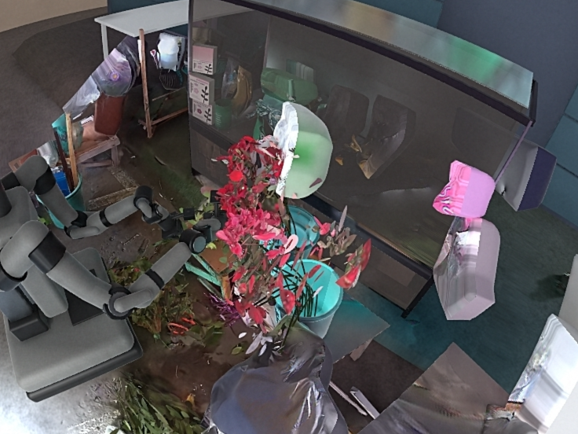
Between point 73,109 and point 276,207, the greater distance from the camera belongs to point 73,109.
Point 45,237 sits 655 millimeters from the camera.
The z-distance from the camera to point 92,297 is 744 millimeters.
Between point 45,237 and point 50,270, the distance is 75 millimeters.
